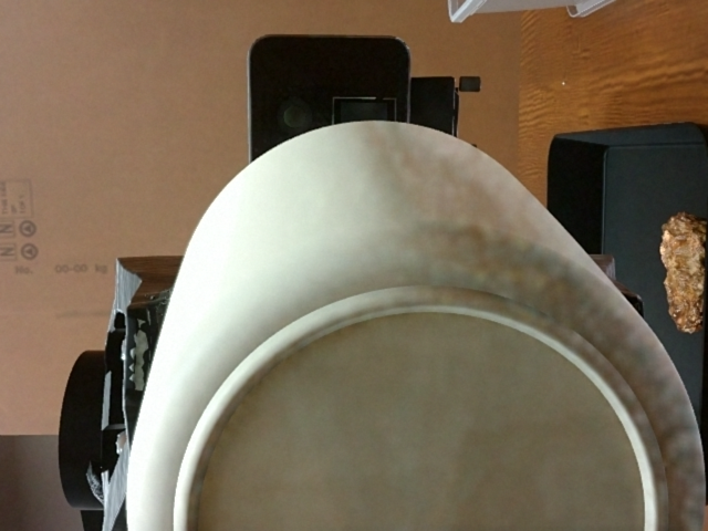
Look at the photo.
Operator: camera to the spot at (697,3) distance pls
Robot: 0.468 m.
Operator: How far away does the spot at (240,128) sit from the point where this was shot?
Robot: 0.899 m.
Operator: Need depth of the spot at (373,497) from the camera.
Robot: 0.076 m.
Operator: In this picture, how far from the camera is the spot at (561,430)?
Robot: 0.076 m.
